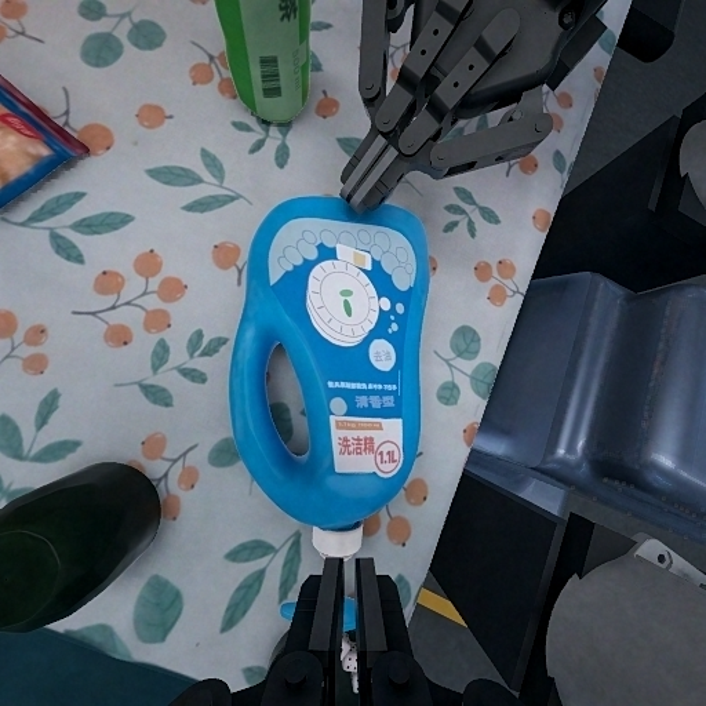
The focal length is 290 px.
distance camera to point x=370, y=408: 18.4 centimetres
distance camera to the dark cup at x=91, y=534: 16.1 centimetres
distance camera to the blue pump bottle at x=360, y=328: 19.0 centimetres
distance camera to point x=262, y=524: 22.7 centimetres
